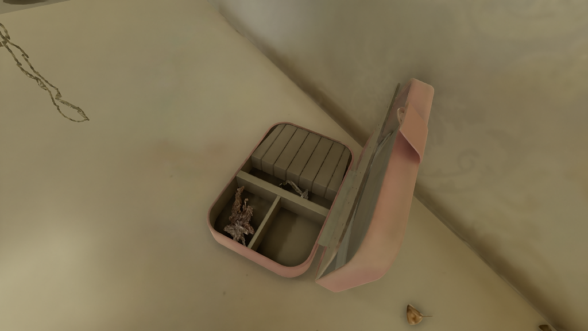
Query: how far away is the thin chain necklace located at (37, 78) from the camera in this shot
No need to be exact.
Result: About 21 centimeters.
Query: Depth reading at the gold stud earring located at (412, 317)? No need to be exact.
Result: That's 23 centimeters.
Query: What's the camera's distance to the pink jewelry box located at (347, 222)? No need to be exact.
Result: Depth: 14 centimeters.
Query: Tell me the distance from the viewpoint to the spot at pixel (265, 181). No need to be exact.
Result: The spot at pixel (265, 181) sits about 27 centimeters away.
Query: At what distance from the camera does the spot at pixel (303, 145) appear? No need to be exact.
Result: Approximately 30 centimeters.
